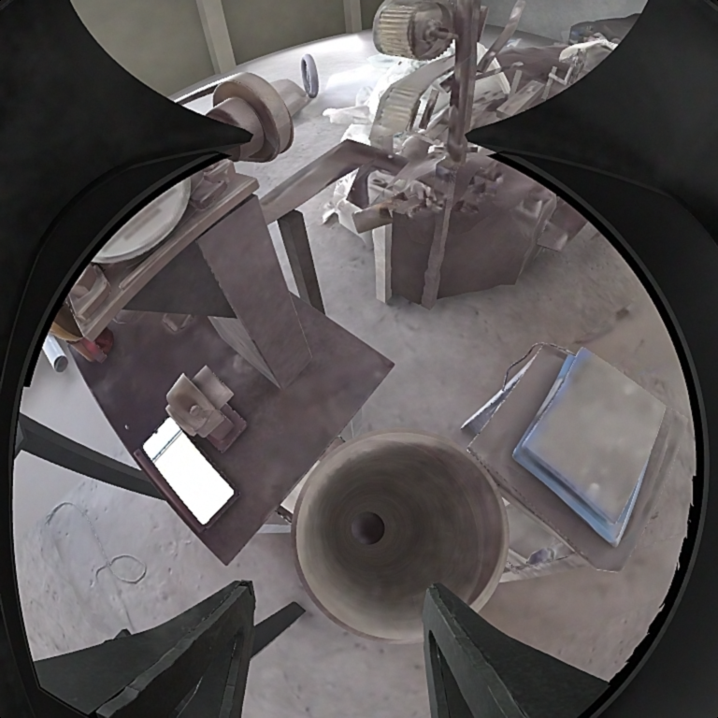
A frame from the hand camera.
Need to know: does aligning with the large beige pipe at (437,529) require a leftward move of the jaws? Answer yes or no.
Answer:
No
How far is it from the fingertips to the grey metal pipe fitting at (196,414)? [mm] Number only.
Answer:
312
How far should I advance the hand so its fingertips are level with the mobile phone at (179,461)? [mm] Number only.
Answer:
342
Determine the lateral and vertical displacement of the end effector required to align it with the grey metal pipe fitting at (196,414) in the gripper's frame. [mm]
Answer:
168 left and 26 down
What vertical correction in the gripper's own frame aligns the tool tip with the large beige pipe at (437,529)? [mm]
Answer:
113 down
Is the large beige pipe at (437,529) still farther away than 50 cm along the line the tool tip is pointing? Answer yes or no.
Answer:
No
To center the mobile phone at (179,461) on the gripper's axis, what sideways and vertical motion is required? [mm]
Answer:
250 left and 124 down
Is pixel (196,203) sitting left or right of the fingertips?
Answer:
left
